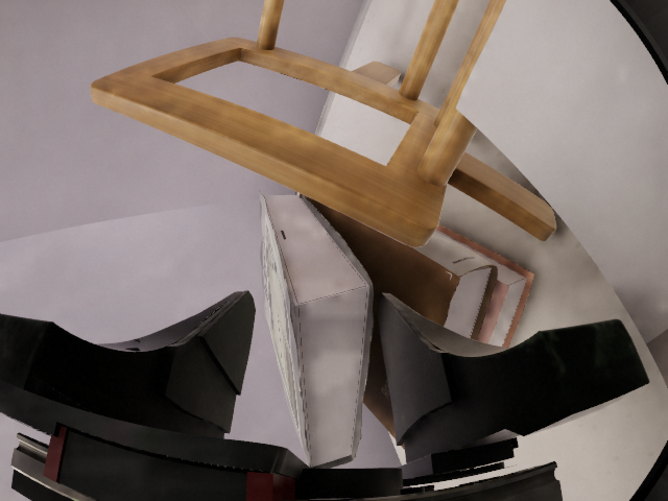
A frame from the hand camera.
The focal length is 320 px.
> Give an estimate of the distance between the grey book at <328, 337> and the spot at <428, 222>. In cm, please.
7.3
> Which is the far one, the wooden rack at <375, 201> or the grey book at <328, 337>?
grey book
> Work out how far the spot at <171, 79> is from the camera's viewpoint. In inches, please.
6.5
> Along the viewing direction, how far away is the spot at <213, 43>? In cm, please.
20.5
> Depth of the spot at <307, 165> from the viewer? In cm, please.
11.9
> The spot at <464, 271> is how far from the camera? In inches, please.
6.0
